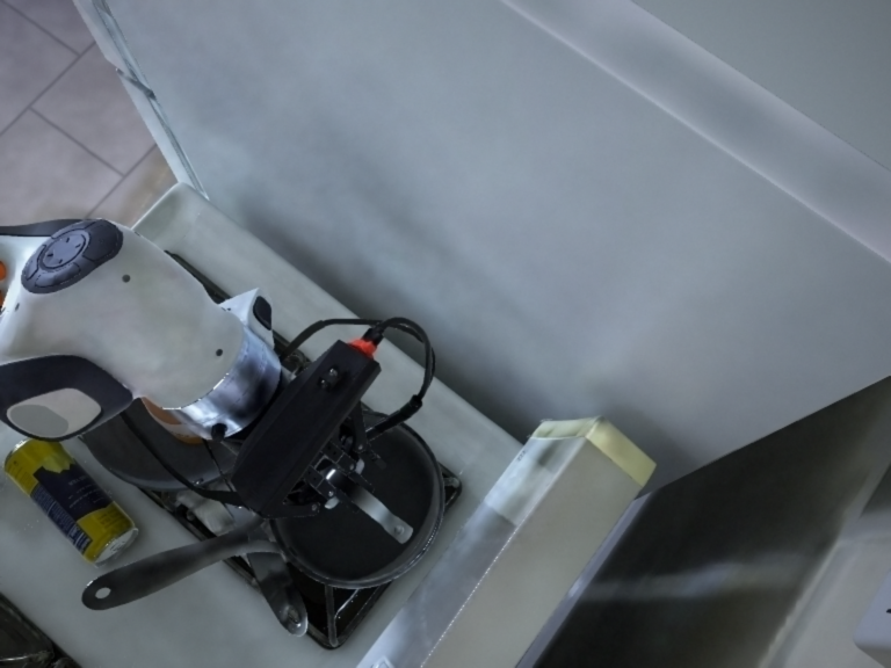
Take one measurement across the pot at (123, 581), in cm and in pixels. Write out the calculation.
True size ≈ 14.9 cm
Edges: (82, 593), (249, 540)
Apparent size = √((249 − 82)² + (593 − 540)²) = 175 px
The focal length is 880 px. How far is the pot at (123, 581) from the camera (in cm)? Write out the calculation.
Distance from the camera = focal length × true size / apparent size = 880 × 14.9 / 175 = 74.9 cm
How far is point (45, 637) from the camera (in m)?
0.908
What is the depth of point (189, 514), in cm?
91.5
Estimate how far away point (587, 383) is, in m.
0.764
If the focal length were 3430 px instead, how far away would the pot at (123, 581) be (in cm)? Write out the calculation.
Distance from the camera = focal length × true size / apparent size = 3430 × 14.9 / 175 = 292.0 cm
